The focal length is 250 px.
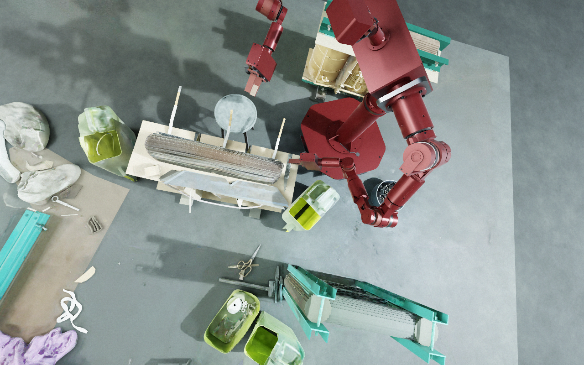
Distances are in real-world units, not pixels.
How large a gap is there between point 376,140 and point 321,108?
0.455 metres

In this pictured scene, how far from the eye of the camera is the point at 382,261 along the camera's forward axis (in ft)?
6.237

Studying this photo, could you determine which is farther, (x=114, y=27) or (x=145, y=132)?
(x=114, y=27)

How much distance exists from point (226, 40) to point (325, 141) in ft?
3.875

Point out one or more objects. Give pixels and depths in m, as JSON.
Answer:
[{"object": "brown board", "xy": [34, 291], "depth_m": 1.509}, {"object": "flat grey panel", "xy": [200, 179], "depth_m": 1.224}, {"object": "teal metal bars", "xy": [7, 273], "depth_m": 1.498}]

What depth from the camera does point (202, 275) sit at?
5.508 feet

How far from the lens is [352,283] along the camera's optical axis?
6.009ft

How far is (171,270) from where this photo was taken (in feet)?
5.430

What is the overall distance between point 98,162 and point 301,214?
127.1cm

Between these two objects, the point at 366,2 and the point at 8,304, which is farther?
the point at 8,304

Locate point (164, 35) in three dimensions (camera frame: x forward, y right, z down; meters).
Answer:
(1.969, -0.992, -1.137)

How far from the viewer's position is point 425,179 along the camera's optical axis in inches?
82.65

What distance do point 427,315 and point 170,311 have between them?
146.5 centimetres

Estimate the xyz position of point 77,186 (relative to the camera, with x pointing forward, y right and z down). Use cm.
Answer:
(165.6, -139.6, 2.5)

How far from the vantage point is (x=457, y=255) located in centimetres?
201.2

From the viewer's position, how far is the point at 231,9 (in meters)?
2.115

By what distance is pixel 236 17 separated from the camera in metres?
2.108
